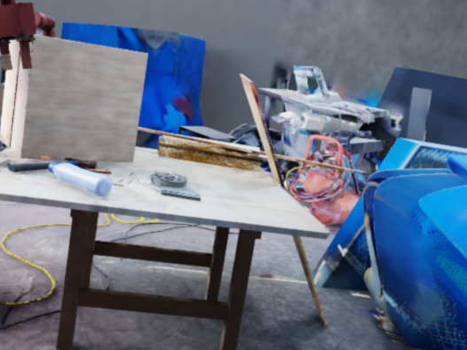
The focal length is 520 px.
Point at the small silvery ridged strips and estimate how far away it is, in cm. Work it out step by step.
Position in the image: (171, 192)
Endpoints: (157, 190), (200, 197)
Size in the image = sqrt((200 - 157)^2 + (197 - 190)^2) = 44 px
True size ≈ 12.9 cm
Distance from the camera = focal length * true size / size in the image = 520 * 12.9 / 44 = 152.5 cm
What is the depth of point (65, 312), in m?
1.543
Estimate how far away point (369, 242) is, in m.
2.007
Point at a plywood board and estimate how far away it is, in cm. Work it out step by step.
Position in the image: (277, 170)
Endpoints: (246, 77), (281, 185)
Size in the image = sqrt((281 - 246)^2 + (185 - 77)^2) = 114 px
True size ≈ 41.9 cm
Distance from the camera = focal length * true size / size in the image = 520 * 41.9 / 114 = 191.1 cm
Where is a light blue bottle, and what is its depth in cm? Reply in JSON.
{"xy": [67, 171], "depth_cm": 143.1}
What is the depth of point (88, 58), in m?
1.744
